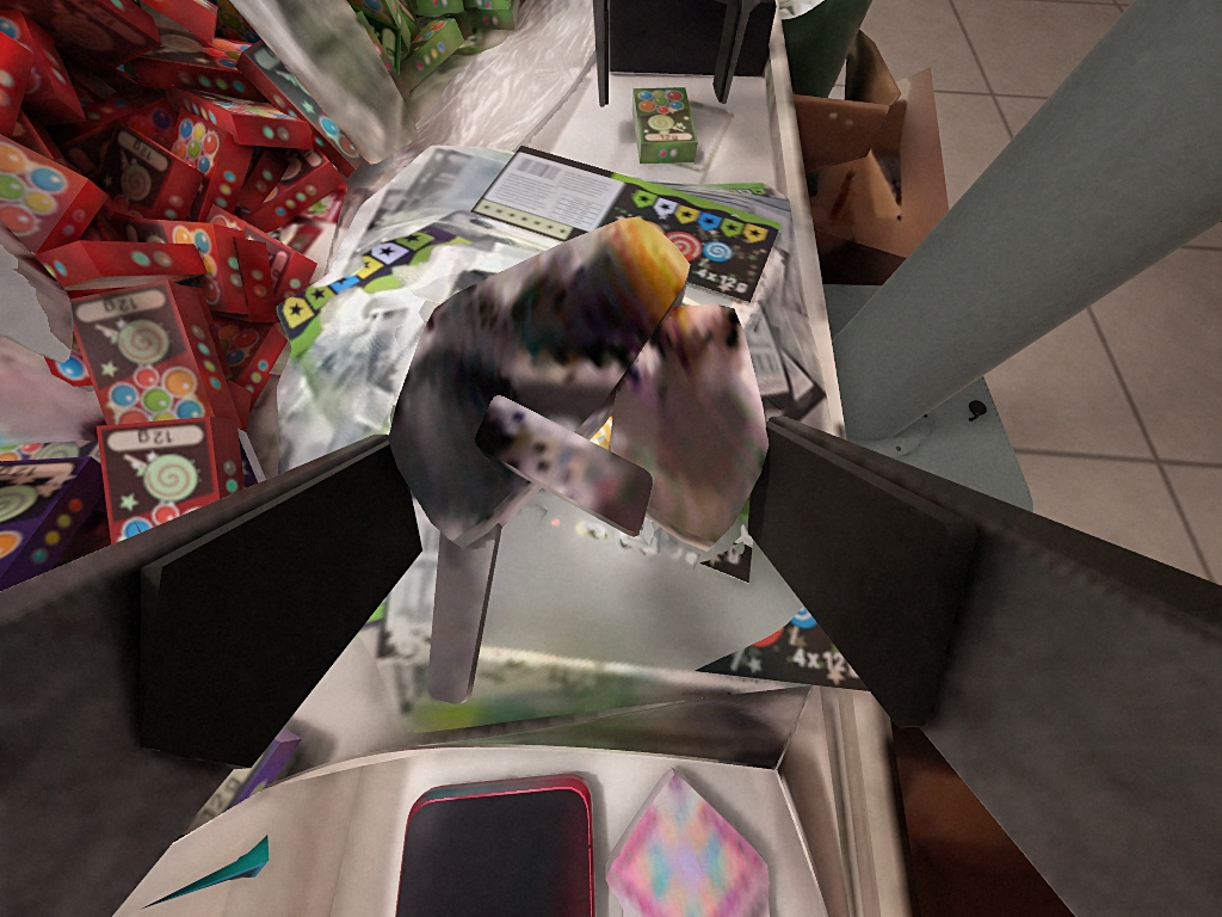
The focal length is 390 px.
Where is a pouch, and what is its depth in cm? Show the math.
Location: (585, 207)
Edge pixels: (497, 176), (766, 263)
Size in pixels = √((766 - 497)² + (263 - 176)²) = 283 px
True size ≈ 18.9 cm
Depth = focal length · true size / size in pixels = 390 · 18.9 / 283 = 26.0 cm
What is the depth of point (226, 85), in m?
0.27
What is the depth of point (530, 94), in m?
0.36
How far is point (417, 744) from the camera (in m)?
0.18
